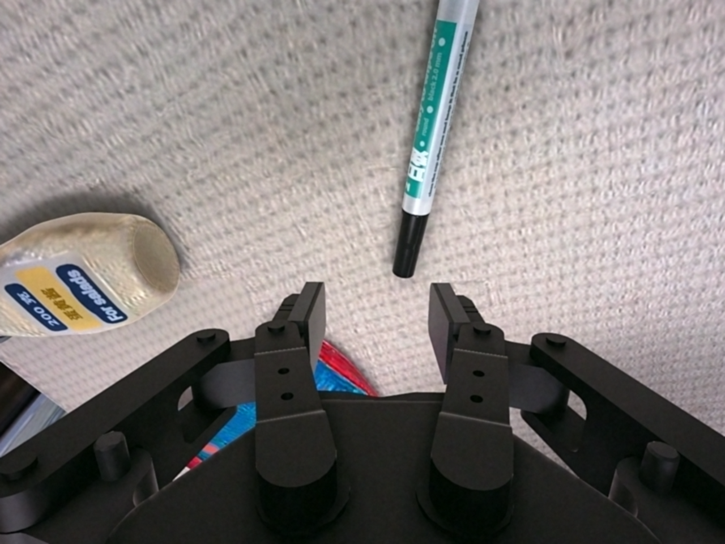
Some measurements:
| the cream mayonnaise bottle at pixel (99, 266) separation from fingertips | 15.9 cm |
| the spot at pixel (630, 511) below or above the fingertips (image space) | below |
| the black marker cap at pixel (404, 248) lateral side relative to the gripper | right |
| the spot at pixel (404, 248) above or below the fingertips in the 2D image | above |
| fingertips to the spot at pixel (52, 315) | 20.2 cm |
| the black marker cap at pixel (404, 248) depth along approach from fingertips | 8.8 cm |
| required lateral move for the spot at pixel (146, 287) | left |
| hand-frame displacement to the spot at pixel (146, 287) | 12.7 cm left, 1.8 cm down and 6.5 cm forward |
